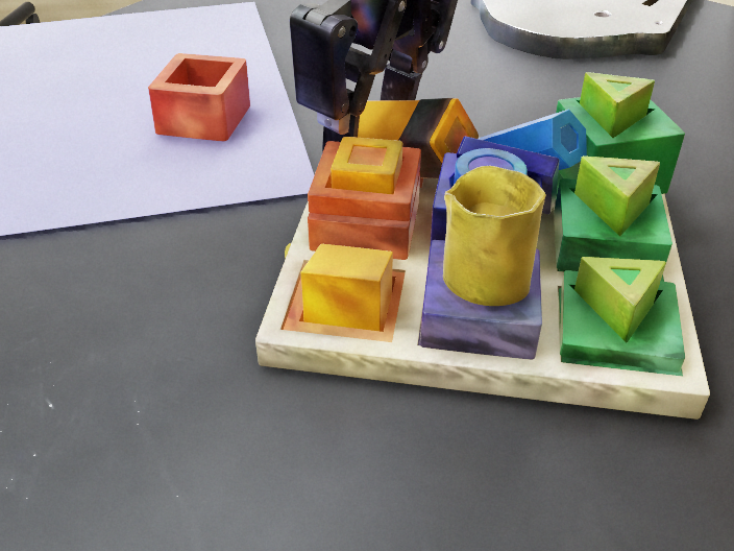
How far off is the green block at x=580, y=342 from whoever took this picture (centimetres)?
=> 36.5 cm
Who's farther from the camera here, the point at x=282, y=159 or the yellow-green block at x=618, y=284?
=> the point at x=282, y=159
What's the camera depth reading for the yellow block at x=375, y=171 (centimetres)?
=> 41.0 cm
In terms of depth, which comes first from the camera: the red hollow block at x=201, y=95 or the golden yellow cylinder at x=487, y=202?
=> the golden yellow cylinder
For the yellow-green triangular peg at x=625, y=103 and the point at x=673, y=404, whose distance to the camera is larger?
=> the yellow-green triangular peg at x=625, y=103
what depth is the point at x=20, y=76 at
I need it in centimetres.
=> 62.9 cm
What depth does the camera see the point at x=622, y=15 at (centimetres)?
=> 67.6 cm
How far off is the point at x=554, y=73 from whoever took this picture (centimetres)?
=> 63.5 cm
